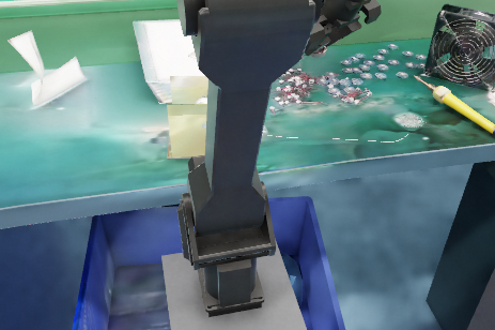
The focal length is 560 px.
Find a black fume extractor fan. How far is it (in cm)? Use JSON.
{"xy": [465, 49], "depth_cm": 96.4}
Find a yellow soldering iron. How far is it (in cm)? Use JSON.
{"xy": [446, 93], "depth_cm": 93.0}
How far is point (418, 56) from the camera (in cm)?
107.2
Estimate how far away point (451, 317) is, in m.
1.418
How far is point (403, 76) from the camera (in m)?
1.009
